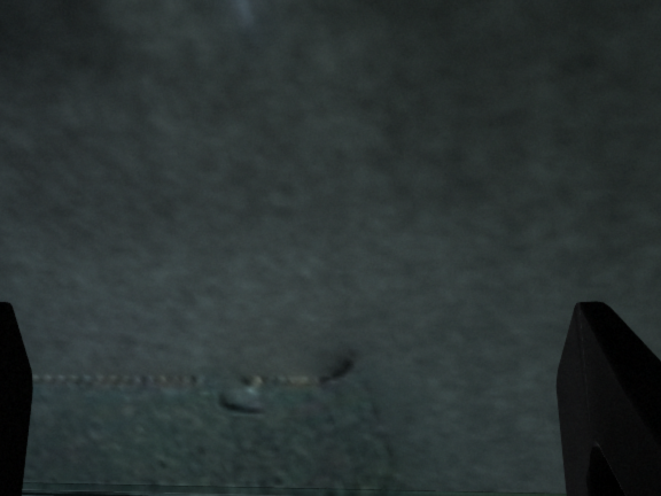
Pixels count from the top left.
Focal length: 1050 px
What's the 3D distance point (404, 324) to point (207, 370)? Just about 23.7 cm.
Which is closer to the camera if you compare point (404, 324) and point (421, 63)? Going with point (421, 63).
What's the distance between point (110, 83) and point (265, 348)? Best guess: 33.1 cm.
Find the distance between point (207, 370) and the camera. I'd estimate 110.3 cm.
